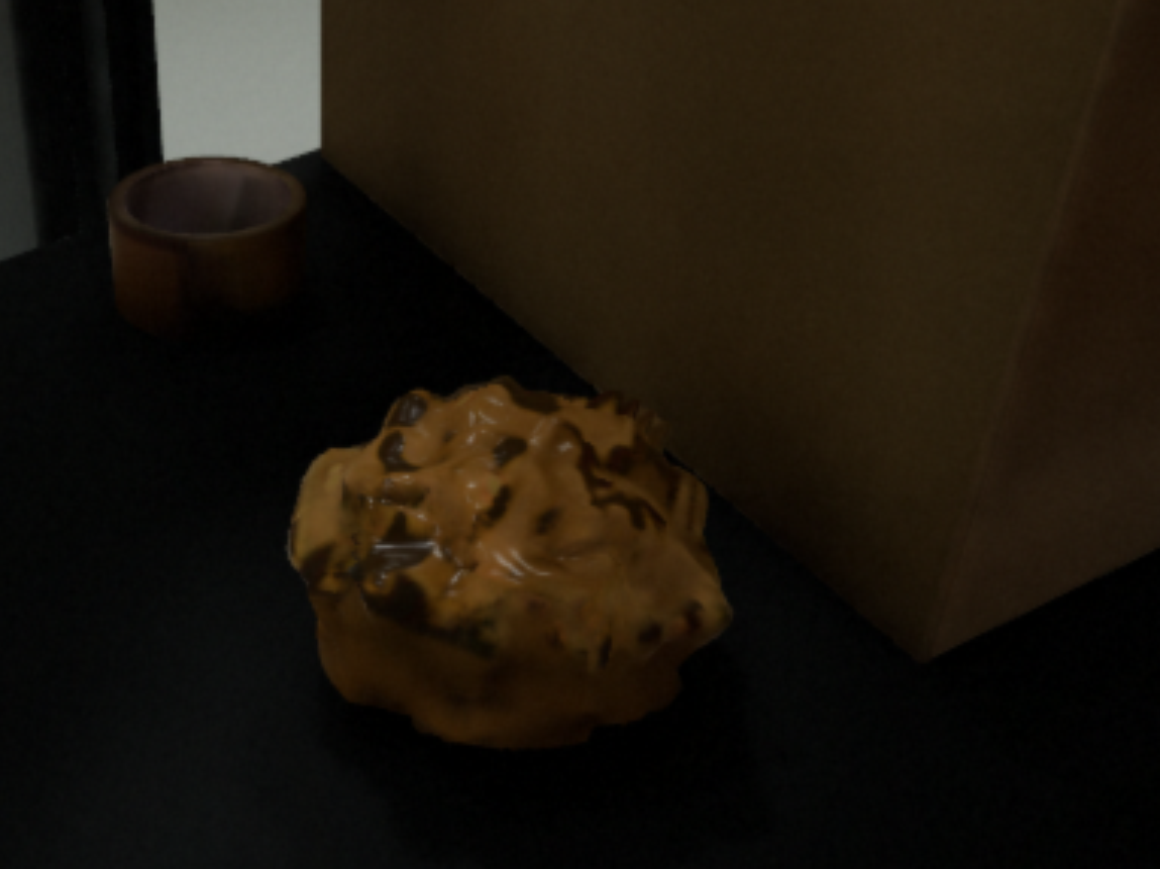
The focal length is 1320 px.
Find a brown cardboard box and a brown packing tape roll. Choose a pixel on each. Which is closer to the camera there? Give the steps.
Brown cardboard box: pixel (1073, 131), depth ≈ 31.6 cm
Brown packing tape roll: pixel (204, 216), depth ≈ 60.2 cm
Comparison: 31.6 < 60.2
Answer: brown cardboard box
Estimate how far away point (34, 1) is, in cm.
80.1
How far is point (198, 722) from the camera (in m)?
0.375
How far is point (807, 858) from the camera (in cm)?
34.1
